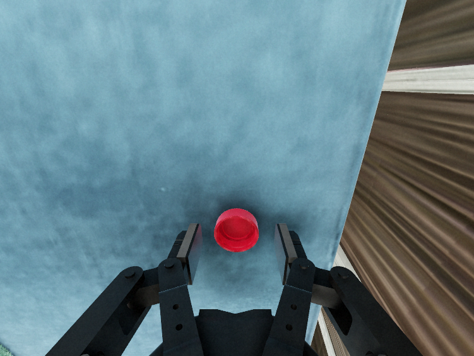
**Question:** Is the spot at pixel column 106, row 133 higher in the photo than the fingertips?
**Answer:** yes

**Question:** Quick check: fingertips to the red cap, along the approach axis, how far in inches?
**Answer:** 0.5 inches

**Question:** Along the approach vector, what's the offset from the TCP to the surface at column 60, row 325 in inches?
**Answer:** 0.7 inches

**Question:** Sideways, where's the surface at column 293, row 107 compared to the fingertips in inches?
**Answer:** 1.3 inches to the right

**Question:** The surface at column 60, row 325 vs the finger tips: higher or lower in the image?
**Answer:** lower

